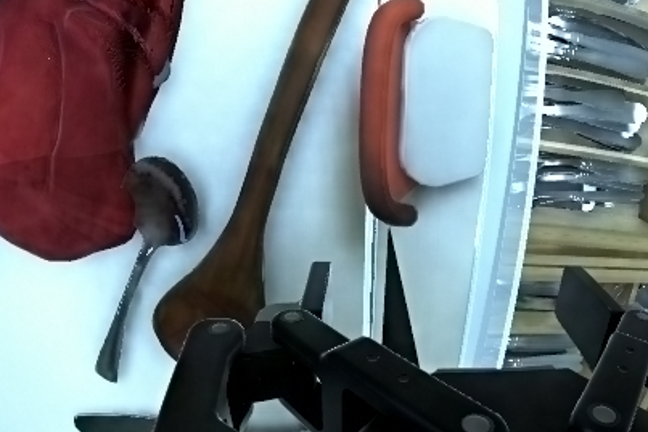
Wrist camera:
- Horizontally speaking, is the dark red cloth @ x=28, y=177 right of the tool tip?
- no
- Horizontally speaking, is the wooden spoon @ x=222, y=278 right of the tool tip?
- no
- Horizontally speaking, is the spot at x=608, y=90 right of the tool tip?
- yes
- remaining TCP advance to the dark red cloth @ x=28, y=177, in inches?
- 1 inch
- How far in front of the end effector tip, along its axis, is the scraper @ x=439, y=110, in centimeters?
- 2 centimeters
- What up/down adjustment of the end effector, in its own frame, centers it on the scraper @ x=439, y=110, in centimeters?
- up: 6 centimeters
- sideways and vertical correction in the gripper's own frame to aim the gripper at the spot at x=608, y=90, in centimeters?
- right: 19 centimeters, up: 8 centimeters
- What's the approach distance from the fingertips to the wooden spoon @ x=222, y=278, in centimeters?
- 4 centimeters
